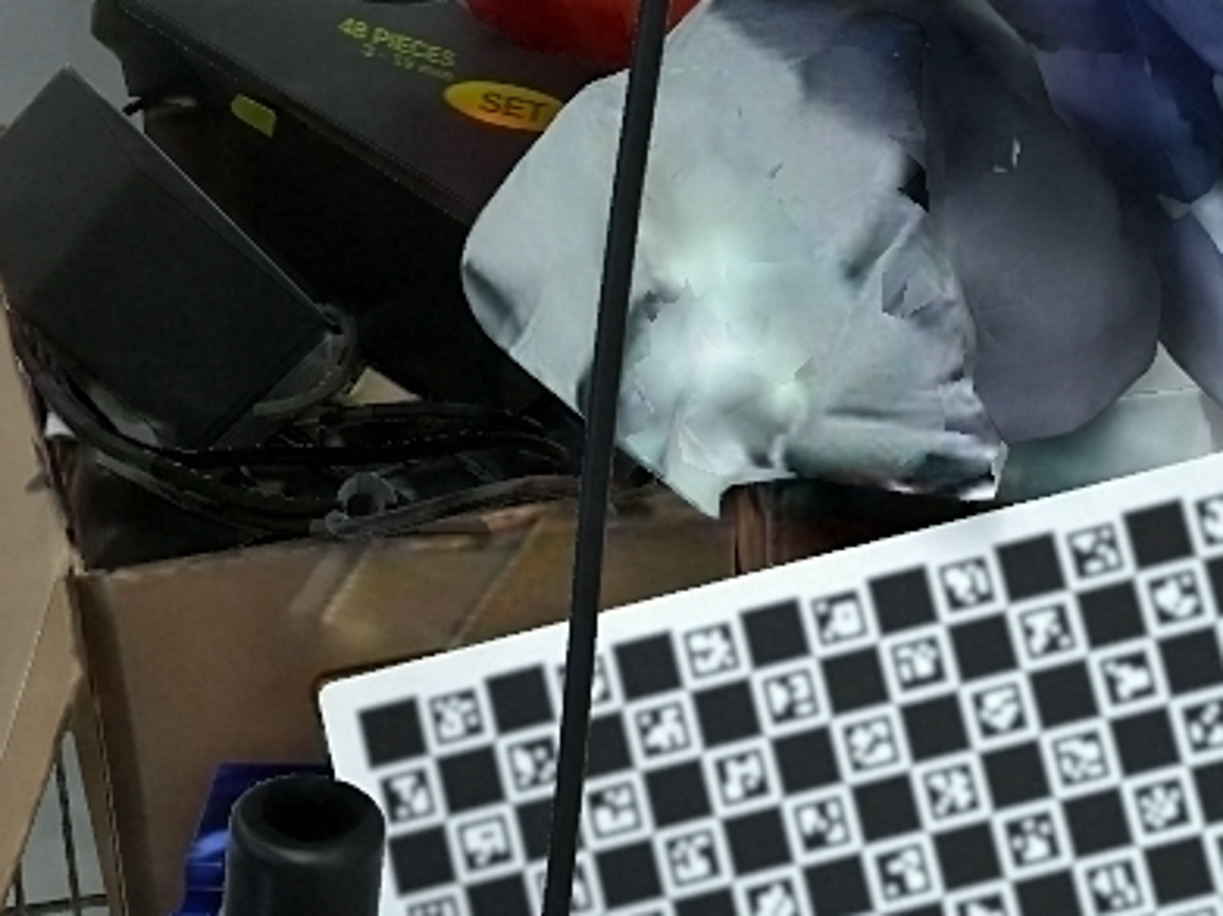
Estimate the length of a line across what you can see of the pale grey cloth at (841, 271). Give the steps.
Actual size ≈ 17.8 cm
Edges: (696, 6), (967, 500)
Size in the image = √((967 - 696)² + (500 - 6)²) = 563 px
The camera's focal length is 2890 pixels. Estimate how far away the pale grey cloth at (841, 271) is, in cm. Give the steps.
Distance = focal length · actual size / size in the image = 2890 · 17.8 / 563 = 91.4 cm
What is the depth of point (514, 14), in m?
1.03
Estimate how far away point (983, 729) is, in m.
0.87
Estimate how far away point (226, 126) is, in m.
1.03
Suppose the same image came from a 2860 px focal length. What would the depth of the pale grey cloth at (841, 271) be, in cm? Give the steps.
Distance = focal length · actual size / size in the image = 2860 · 17.8 / 563 = 90.4 cm
